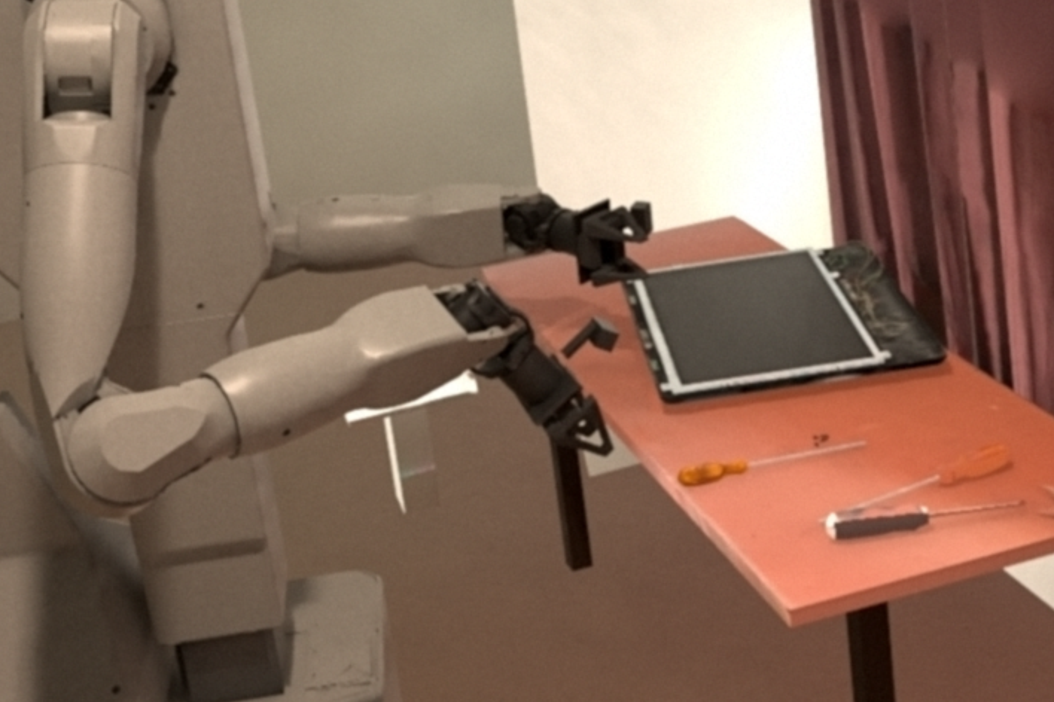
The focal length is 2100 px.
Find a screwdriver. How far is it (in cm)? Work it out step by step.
Position in the image: (898, 521)
Endpoints: (826, 527), (1024, 501)
Apparent size = sqrt((1024 - 826)^2 + (527 - 501)^2) = 200 px
Physical size: about 21.9 cm
Depth = focal length * physical size / apparent size = 2100 * 21.9 / 200 = 229.9 cm
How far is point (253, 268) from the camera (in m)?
2.420
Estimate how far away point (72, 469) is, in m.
2.037
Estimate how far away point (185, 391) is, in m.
2.100
